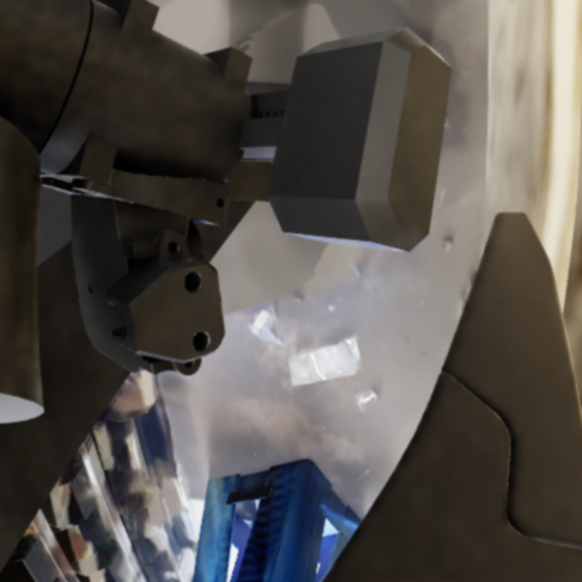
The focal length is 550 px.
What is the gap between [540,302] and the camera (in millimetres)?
48

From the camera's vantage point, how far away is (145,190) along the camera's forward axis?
159 mm

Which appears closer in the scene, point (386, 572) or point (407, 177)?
point (386, 572)

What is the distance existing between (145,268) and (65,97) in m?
0.054

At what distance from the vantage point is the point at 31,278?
115 mm

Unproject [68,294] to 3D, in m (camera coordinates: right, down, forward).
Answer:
(-0.147, 0.008, 0.347)

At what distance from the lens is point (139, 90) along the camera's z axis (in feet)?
0.490

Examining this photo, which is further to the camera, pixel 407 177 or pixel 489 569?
pixel 407 177

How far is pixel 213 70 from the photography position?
0.568 ft

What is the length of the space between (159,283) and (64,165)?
0.153 feet

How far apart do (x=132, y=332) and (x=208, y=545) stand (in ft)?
4.664

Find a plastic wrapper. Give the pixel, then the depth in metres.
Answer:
[314,367], 1.319 metres

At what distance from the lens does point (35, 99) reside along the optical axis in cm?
13.1

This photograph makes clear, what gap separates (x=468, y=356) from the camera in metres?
0.043

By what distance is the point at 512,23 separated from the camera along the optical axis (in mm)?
69

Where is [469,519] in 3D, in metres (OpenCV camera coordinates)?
(0.010, 0.014, 0.030)

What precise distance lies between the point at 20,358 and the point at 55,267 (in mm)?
245
